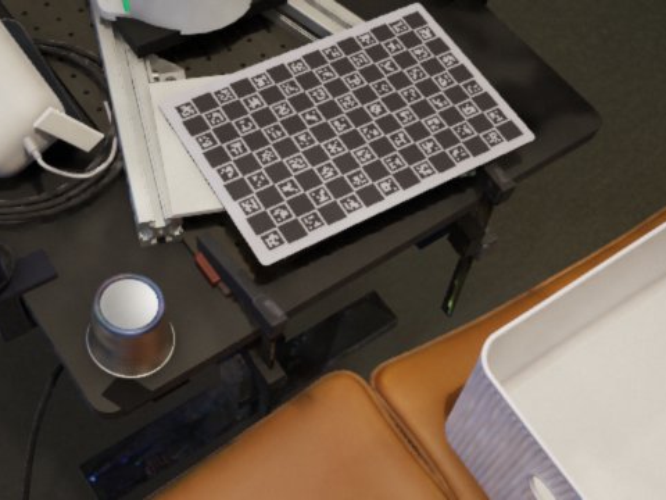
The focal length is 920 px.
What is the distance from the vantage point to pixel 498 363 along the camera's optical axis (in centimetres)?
75.0

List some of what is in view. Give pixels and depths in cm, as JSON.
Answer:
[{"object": "metallic cup", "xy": [135, 310], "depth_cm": 72.7}]

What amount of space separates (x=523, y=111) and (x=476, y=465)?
15.48 inches

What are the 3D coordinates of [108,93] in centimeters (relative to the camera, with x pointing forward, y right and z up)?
(89.4, -21.7, 15.1)

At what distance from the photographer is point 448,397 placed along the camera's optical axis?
832mm

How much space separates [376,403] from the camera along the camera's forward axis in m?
0.82

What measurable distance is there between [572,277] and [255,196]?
1.152 feet

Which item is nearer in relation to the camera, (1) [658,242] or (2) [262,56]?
(1) [658,242]

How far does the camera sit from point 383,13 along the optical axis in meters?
1.03

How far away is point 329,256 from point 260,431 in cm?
17.0

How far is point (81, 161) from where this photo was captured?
2.874 feet

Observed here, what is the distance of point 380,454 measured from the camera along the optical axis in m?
0.79

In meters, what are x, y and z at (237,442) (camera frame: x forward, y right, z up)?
(0.809, -0.083, -0.168)

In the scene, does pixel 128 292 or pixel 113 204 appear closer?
pixel 128 292

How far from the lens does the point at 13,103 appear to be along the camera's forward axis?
77.5 cm

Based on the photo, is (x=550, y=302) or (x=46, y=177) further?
(x=46, y=177)

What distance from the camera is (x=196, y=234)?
839 mm

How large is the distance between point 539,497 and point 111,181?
47.4 cm
